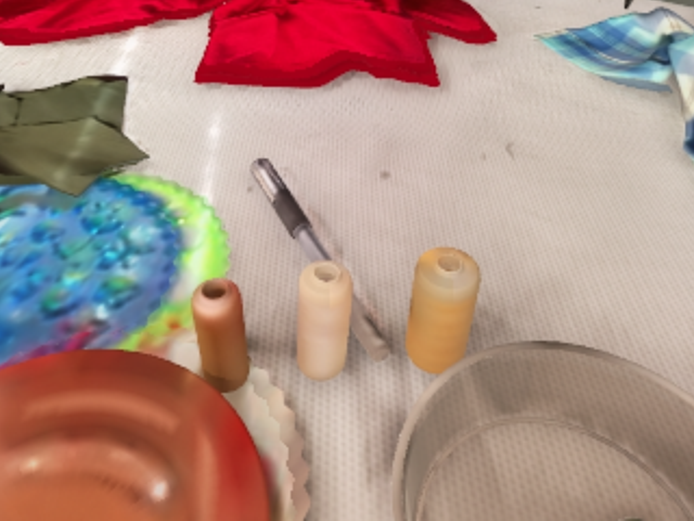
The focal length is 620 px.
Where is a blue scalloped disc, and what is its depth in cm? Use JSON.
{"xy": [59, 281], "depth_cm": 30.0}
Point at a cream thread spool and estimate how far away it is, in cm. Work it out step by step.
Pixel: (317, 359)
Endpoints: (297, 319), (349, 323)
Apparent size = sqrt((349 - 297)**2 + (323 - 319)**2) = 52 px
Actual size ~ 2.1 cm
Distance = focal length * actual size / apparent size = 620 * 2.1 / 52 = 25.0 cm
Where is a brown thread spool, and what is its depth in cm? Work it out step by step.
Pixel: (228, 339)
Endpoints: (197, 337), (244, 332)
Apparent size = sqrt((244 - 197)**2 + (337 - 332)**2) = 47 px
Actual size ~ 1.8 cm
Distance = focal length * actual size / apparent size = 620 * 1.8 / 47 = 23.7 cm
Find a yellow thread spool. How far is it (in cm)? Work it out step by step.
Pixel: (432, 335)
Endpoints: (410, 305), (472, 315)
Apparent size = sqrt((472 - 410)**2 + (315 - 305)**2) = 63 px
Actual size ~ 2.4 cm
Distance = focal length * actual size / apparent size = 620 * 2.4 / 63 = 23.6 cm
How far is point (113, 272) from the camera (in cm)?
30.6
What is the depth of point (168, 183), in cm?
36.6
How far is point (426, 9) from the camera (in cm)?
56.4
